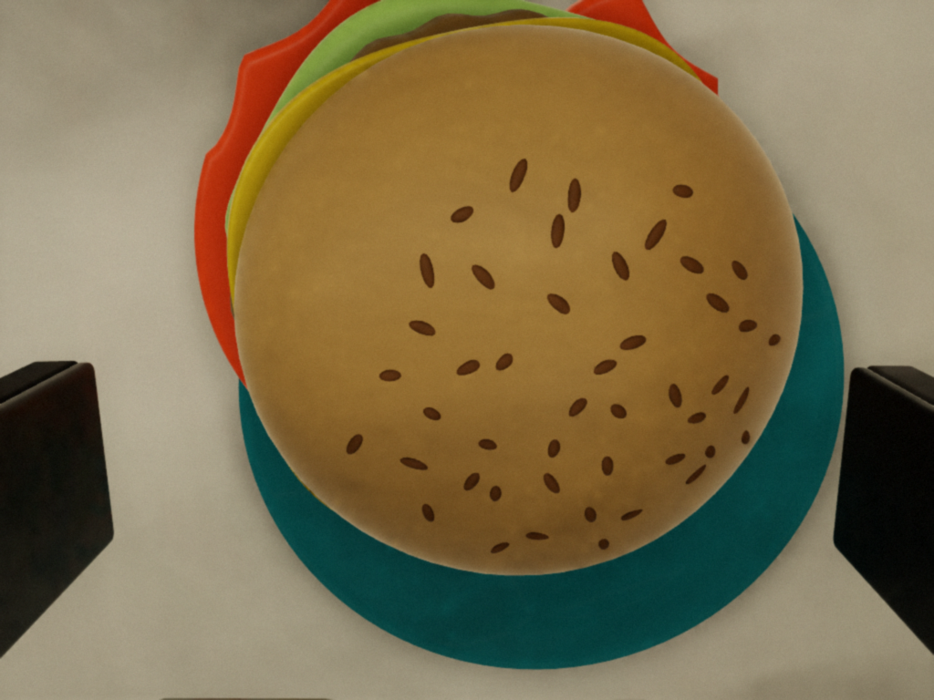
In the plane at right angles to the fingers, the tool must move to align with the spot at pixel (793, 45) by 0.053m right and 0.051m up.
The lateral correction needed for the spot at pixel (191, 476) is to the left.
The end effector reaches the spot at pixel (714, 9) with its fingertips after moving 0.040m right, 0.057m up and 0.042m forward.
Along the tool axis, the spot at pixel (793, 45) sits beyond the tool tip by 0.042m.
